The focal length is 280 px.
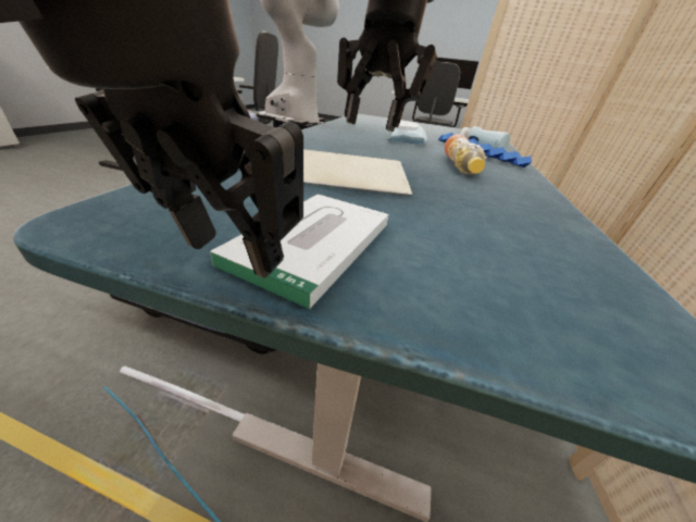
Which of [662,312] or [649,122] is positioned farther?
[649,122]

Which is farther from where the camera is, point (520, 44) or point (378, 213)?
point (520, 44)

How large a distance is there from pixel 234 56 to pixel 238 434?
0.932 meters

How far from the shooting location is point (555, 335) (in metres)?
0.240

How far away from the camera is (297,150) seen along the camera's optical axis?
0.432 feet

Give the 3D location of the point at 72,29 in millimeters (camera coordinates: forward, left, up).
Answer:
(90, 88, 74)

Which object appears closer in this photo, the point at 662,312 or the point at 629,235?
the point at 662,312

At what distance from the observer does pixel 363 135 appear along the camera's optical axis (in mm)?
926

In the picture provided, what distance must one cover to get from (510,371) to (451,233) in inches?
8.52

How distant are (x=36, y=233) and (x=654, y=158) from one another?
4.645 ft

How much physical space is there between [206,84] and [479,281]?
28.3 cm

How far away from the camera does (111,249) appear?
0.278 m

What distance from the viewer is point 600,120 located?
1128 millimetres

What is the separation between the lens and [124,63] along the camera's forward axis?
98mm

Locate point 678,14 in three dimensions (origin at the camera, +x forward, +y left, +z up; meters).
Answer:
(0.877, -1.029, 0.768)

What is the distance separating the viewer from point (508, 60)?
1.172m

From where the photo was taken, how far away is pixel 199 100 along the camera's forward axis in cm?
11.6
